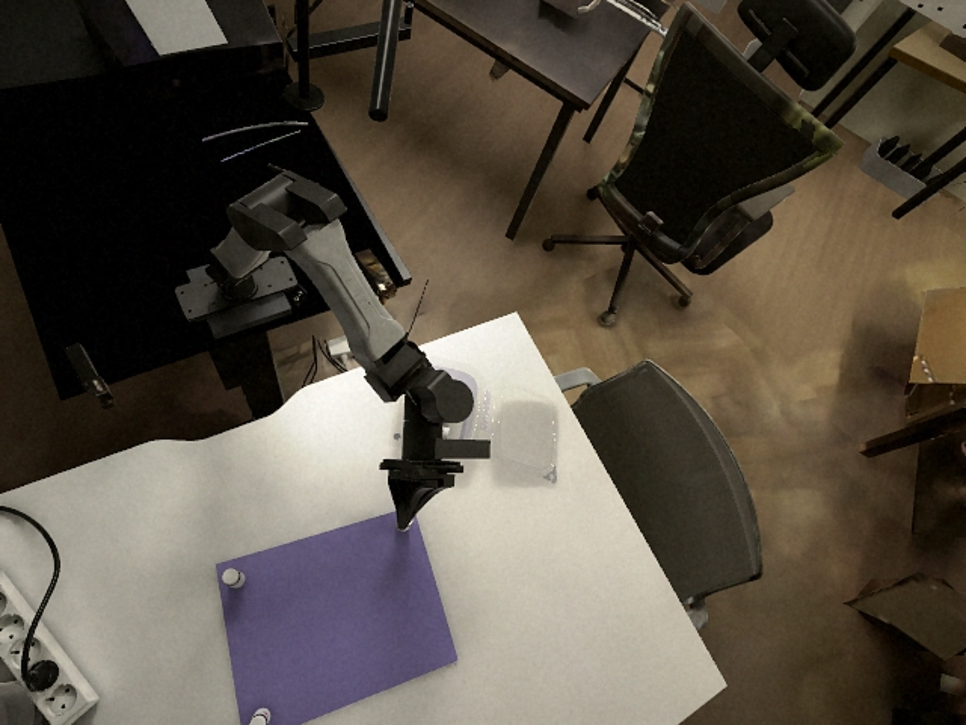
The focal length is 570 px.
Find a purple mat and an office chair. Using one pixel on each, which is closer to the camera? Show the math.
Purple mat: pixel (287, 638), depth ≈ 88.5 cm
Office chair: pixel (705, 182), depth ≈ 161.2 cm
Depths: 88.5 < 161.2
Closer to the camera: purple mat
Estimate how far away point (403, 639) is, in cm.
92.1
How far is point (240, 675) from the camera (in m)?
0.851
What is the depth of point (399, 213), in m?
2.193
